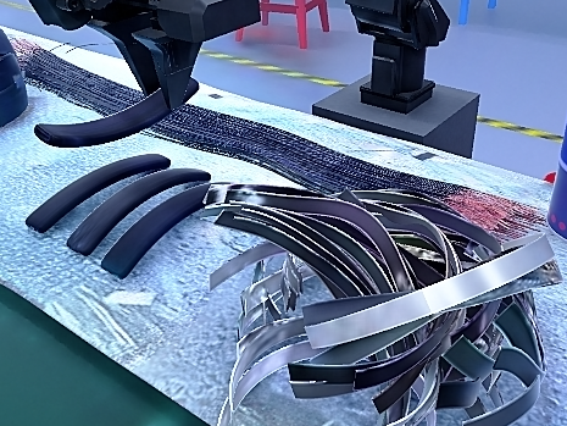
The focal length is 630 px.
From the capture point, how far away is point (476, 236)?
398mm

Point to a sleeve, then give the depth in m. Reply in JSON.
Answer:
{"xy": [93, 137], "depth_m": 0.442}

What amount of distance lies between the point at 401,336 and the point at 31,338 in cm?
24.5

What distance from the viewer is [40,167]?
590mm

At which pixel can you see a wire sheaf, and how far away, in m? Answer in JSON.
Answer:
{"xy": [310, 143], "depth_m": 0.597}

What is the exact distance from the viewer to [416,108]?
0.693m

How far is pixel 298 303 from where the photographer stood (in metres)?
0.421

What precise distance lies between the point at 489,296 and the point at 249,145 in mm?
331

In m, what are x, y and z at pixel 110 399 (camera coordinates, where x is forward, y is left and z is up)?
(0.374, 0.101, -0.108)

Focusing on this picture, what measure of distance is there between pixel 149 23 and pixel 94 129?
0.328 ft

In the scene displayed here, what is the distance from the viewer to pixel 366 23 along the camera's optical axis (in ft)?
2.243

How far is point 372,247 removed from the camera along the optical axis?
1.339 feet

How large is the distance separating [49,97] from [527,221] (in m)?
0.550

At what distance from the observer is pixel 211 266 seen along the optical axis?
45.7 centimetres

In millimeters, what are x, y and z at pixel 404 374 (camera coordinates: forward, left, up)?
(311, -58, -77)

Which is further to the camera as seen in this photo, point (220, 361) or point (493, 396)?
point (220, 361)

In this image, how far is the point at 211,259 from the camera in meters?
0.464
